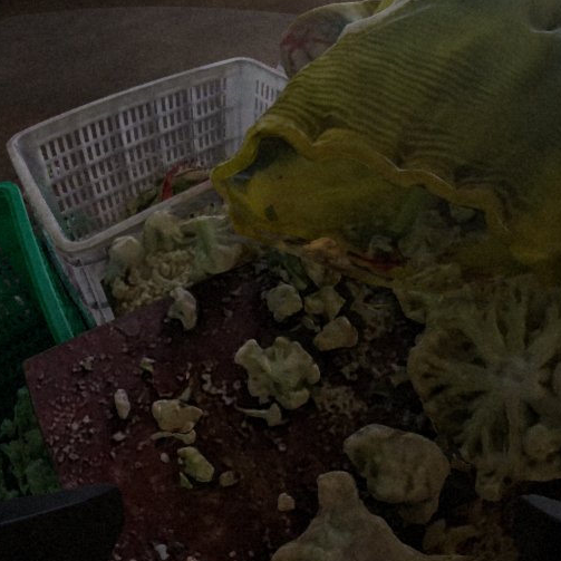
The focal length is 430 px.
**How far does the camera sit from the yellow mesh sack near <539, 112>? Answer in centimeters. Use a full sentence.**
From where the picture was taken, the yellow mesh sack near <539, 112> is about 25.4cm away.

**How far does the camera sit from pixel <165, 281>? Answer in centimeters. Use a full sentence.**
From where the picture was taken, pixel <165, 281> is about 45.6cm away.

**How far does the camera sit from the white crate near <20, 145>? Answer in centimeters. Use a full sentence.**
From where the picture was taken, the white crate near <20, 145> is about 62.1cm away.

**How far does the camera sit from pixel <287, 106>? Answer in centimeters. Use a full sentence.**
From where the picture was taken, pixel <287, 106> is about 29.6cm away.

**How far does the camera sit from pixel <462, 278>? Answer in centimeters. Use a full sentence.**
From where the picture was taken, pixel <462, 278> is about 41.9cm away.

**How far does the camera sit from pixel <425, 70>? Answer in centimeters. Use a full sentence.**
From where the picture was taken, pixel <425, 70> is about 26.2cm away.

